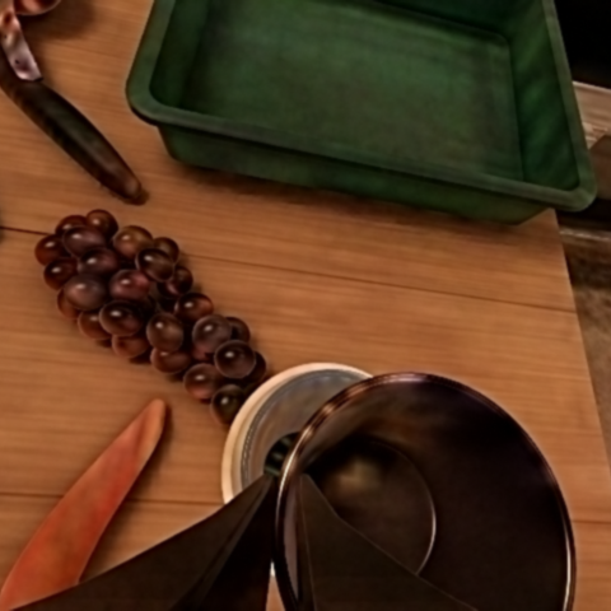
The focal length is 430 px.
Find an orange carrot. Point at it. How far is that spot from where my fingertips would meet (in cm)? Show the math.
Where the fingertips would meet: at (284, 487), depth ~ 10.6 cm
Orange carrot: at (64, 553), depth ~ 19.9 cm
Ahead = object depth - fingertip depth = 19.9 - 10.6 = 9.3 cm
Right of the fingertips ~ -10.8 cm
Down from the fingertips ~ 7.0 cm
Total distance = sqrt(ahead**2 + right**2 + down**2) = sqrt(9.3**2 + (-10.8)**2 + 7.0**2) = 15.9 cm
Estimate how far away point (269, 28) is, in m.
0.398
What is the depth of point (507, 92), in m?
0.433
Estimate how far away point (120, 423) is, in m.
0.250
